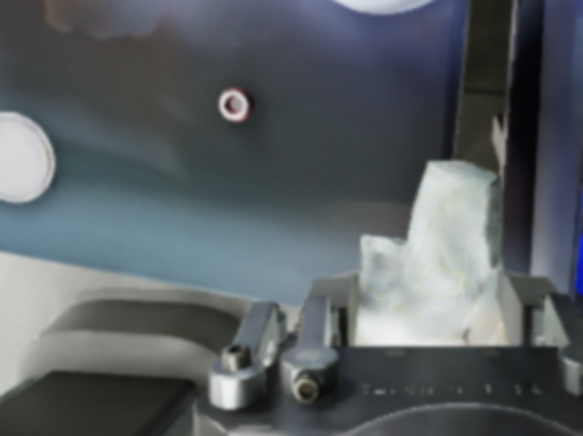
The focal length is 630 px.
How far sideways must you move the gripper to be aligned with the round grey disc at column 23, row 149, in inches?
7.5 left
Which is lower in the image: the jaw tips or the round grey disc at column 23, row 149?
the jaw tips
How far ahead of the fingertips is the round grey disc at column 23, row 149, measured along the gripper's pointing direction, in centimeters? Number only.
7.1
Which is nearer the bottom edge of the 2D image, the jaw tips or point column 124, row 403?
point column 124, row 403
